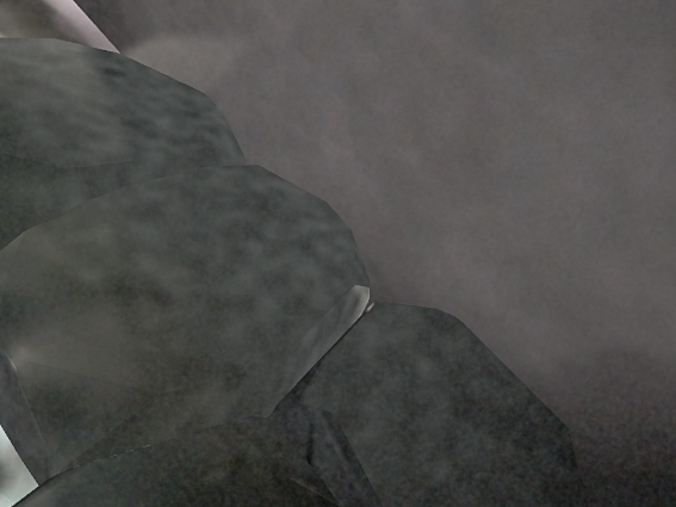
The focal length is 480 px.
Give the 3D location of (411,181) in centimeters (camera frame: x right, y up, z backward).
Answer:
(1.7, 1.6, -10.5)

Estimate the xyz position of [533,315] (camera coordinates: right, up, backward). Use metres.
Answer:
(0.040, -0.013, -0.094)

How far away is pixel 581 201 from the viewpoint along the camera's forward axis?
0.08m

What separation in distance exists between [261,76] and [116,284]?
0.225ft

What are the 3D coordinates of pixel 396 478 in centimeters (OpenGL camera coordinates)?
(1.0, -3.7, -7.8)

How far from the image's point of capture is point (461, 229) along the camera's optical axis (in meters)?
0.10

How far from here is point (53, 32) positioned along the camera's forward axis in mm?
177

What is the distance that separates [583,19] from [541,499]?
8.1 centimetres

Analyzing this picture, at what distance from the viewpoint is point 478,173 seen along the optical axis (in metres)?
0.09

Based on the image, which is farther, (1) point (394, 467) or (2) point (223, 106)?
(2) point (223, 106)

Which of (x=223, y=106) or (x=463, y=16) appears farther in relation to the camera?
(x=223, y=106)

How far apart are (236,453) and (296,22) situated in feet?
0.30

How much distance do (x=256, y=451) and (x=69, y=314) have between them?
3.7cm

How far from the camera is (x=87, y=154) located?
10.8cm

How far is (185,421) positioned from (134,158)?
0.06 m

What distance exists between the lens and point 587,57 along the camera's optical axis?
71 millimetres

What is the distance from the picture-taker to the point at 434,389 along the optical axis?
0.298 ft

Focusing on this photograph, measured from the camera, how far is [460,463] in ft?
0.27

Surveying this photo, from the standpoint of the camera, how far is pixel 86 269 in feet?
0.29
